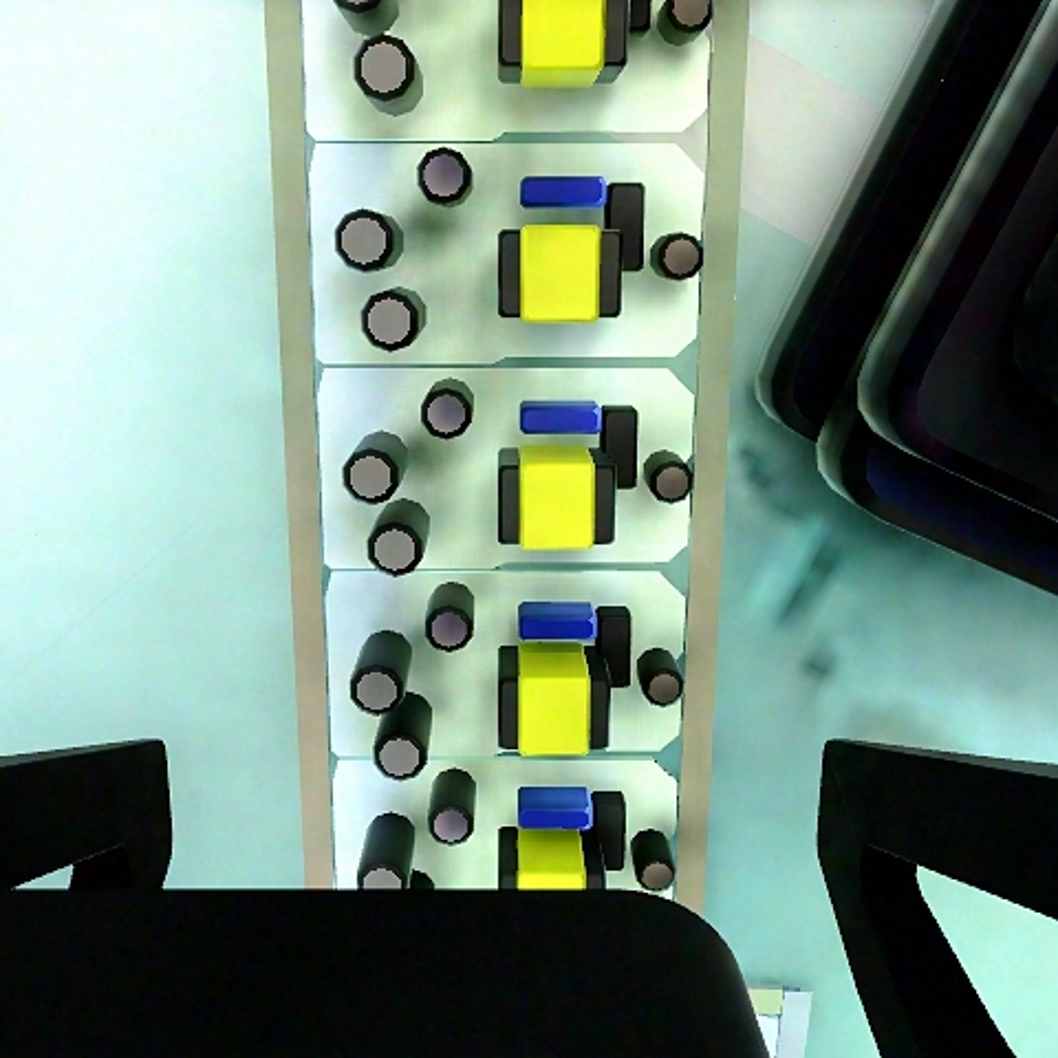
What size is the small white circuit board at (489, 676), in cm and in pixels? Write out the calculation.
Actual span ~ 5.4 cm
Opposite edges: (328, 676), (683, 676)
Span in pixels = 683 - 328 = 355 px
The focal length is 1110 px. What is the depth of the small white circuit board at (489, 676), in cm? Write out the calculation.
Depth = focal length * actual span / span in pixels = 1110 * 5.4 / 355 = 16.9 cm
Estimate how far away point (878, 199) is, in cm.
14.1
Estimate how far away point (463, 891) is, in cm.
4.7
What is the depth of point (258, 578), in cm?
16.7
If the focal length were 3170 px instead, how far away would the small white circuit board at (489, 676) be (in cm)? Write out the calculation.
Depth = focal length * actual span / span in pixels = 3170 * 5.4 / 355 = 48.2 cm
